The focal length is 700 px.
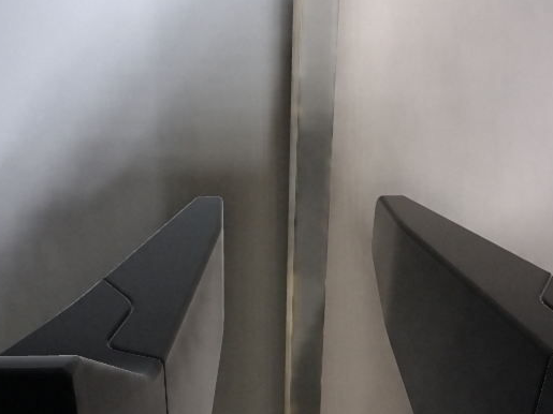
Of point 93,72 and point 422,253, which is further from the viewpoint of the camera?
point 93,72

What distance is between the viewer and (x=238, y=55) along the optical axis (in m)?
0.12

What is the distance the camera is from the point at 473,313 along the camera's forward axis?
0.08 m

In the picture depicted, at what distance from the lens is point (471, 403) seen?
0.256 ft

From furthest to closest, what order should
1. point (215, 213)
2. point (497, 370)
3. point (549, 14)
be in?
point (549, 14) → point (215, 213) → point (497, 370)

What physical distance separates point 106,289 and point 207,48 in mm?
62

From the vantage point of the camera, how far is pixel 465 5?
0.397 ft

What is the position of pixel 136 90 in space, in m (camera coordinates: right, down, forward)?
(-0.025, -0.021, 0.125)

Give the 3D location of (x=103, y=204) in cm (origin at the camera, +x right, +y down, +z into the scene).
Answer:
(-3.3, -0.1, 13.2)

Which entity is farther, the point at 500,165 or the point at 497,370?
the point at 500,165

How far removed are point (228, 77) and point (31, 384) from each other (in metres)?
0.10

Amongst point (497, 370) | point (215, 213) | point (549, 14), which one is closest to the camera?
point (497, 370)

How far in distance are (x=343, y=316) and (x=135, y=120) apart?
0.182 ft

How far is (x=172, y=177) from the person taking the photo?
131 millimetres

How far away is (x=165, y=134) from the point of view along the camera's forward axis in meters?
0.13

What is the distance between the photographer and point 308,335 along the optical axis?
11.2 cm

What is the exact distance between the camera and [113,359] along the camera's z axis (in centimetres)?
6.0

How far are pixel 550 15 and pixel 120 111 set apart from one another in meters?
0.08

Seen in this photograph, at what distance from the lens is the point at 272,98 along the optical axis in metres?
0.13

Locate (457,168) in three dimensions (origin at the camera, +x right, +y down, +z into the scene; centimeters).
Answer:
(3.3, -0.7, 13.1)

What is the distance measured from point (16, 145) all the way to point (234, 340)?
0.06 m

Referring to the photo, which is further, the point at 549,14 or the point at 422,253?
the point at 549,14

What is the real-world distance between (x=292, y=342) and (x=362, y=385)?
0.132 ft
